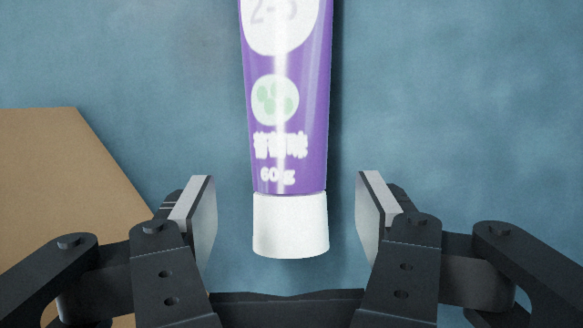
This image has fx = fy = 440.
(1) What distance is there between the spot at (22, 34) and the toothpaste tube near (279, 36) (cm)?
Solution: 15.1 cm
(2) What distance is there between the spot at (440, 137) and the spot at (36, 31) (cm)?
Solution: 21.2 cm
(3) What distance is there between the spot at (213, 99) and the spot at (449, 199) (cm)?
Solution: 12.0 cm
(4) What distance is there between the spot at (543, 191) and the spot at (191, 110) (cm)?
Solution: 16.4 cm
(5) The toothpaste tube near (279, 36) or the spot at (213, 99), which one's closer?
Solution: the toothpaste tube near (279, 36)
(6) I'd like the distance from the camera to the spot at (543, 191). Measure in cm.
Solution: 18.8 cm
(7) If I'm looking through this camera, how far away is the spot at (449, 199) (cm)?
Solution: 19.7 cm
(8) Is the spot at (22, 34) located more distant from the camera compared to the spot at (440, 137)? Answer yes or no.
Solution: yes
